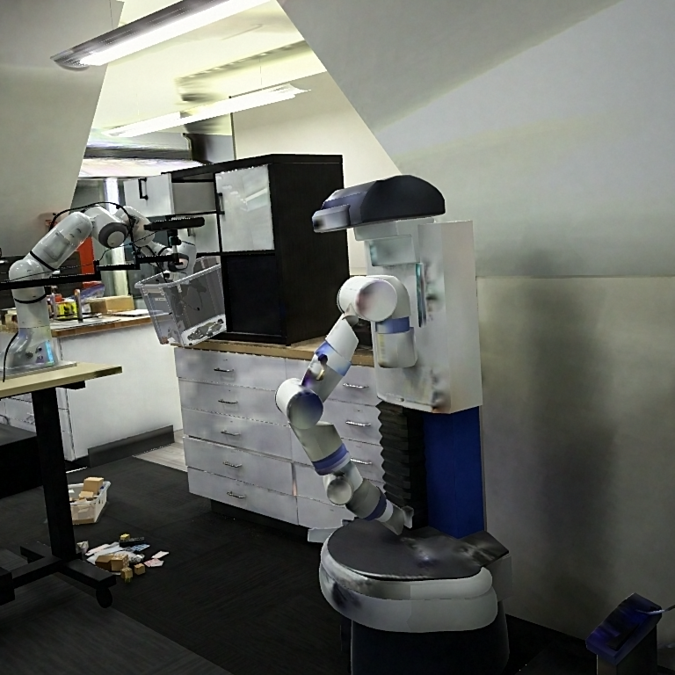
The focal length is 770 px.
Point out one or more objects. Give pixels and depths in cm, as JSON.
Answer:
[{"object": "counter drawer", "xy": [196, 417], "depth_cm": 359.1}, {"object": "brown carton", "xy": [106, 307], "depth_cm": 505.5}]

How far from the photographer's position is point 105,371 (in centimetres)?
274.2

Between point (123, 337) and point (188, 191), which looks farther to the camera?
point (123, 337)

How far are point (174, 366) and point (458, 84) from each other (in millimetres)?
3190

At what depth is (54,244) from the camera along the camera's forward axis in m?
2.792

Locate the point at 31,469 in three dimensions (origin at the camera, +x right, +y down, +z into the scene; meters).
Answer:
(-1.689, 0.729, 4.250)

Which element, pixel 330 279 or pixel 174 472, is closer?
pixel 330 279

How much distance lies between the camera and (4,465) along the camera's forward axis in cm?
413.1

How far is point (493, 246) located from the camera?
2.386m

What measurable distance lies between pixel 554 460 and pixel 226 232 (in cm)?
166.9

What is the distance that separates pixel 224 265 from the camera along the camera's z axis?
130.72 inches

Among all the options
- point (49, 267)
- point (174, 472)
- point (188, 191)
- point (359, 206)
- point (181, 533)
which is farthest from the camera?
point (174, 472)

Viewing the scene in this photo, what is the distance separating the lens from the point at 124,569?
3.055 m

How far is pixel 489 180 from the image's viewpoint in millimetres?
2360

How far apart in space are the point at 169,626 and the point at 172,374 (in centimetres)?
256.7

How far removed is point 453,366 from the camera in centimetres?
214.5

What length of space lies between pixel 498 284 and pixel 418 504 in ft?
2.367

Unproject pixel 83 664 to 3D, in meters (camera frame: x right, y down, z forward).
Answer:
(-0.805, 1.036, 2.446)
